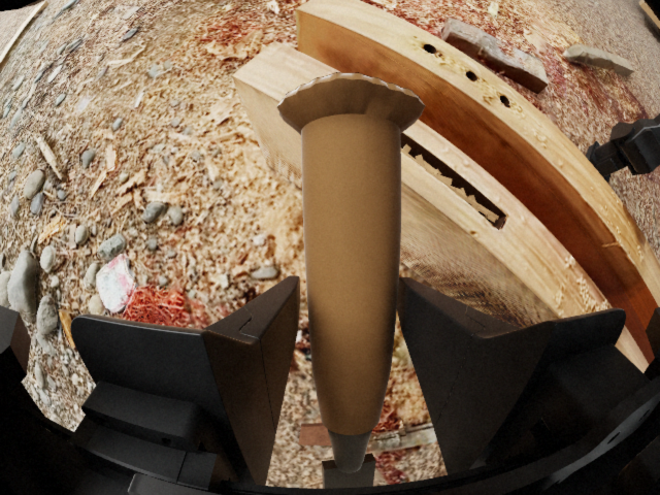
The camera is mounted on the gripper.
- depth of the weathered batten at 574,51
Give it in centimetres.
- 40.9 centimetres
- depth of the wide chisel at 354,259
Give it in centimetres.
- 8.4 centimetres
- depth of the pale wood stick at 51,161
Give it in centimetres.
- 34.1 centimetres
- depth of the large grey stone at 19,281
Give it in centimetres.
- 28.4 centimetres
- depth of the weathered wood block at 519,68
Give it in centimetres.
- 36.3 centimetres
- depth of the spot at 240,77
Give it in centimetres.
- 16.0 centimetres
